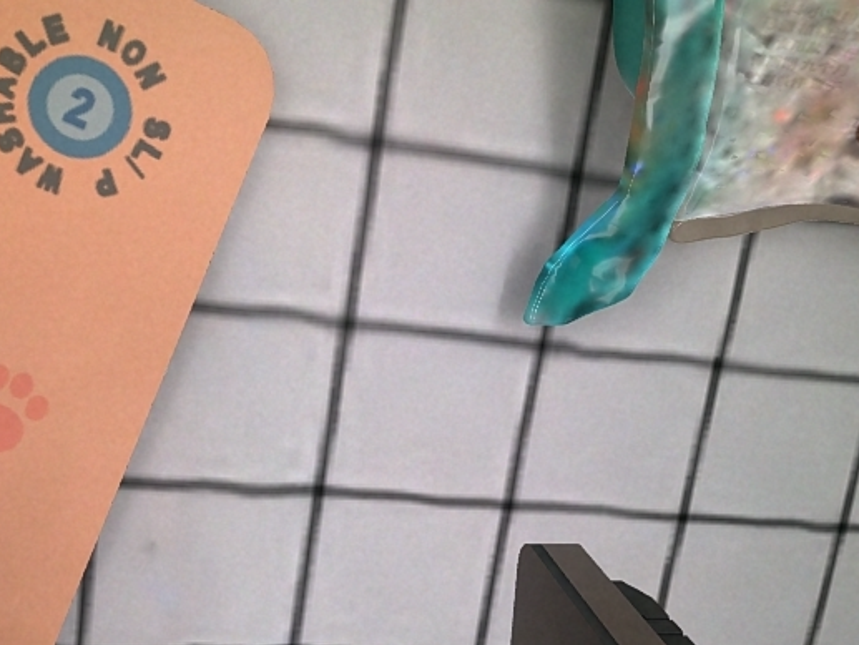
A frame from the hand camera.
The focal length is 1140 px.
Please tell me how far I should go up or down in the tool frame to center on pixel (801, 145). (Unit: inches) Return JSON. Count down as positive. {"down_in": -2.2}
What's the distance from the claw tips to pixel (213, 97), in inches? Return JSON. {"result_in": 4.4}
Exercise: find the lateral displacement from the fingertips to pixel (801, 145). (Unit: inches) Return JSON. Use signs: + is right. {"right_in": 4.9}
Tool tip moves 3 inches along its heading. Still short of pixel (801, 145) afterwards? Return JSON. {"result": true}
